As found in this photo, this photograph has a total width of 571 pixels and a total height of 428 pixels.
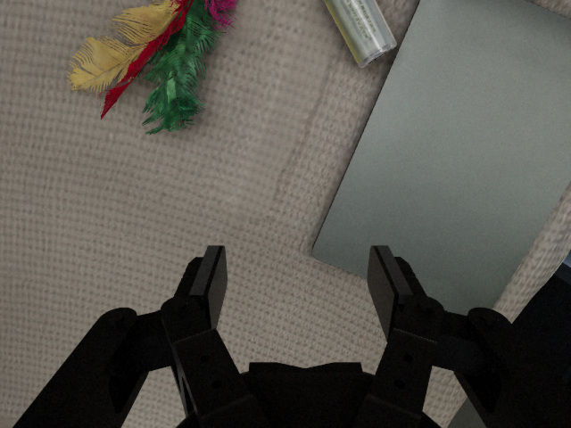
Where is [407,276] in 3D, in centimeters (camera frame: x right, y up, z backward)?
(4.8, -2.5, -14.5)

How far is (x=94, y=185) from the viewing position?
0.422 meters

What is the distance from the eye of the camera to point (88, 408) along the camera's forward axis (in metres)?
0.092

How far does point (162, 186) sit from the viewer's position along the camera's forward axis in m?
0.417

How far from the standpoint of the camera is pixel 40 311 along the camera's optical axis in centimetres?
47.5

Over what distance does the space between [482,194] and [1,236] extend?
552 millimetres

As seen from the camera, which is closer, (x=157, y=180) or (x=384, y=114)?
(x=384, y=114)

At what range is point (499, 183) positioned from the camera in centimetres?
37.0

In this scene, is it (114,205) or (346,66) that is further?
(114,205)

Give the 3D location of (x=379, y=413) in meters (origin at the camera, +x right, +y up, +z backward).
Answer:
(0.020, -0.042, -0.079)

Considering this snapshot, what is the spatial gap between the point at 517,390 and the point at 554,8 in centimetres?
38.8

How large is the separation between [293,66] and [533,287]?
358 millimetres

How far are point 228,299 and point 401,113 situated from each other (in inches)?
11.23

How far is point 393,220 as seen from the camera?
388 mm

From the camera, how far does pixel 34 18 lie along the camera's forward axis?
37.9cm

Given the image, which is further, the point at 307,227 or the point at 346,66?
the point at 307,227

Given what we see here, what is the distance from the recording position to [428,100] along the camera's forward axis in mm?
354

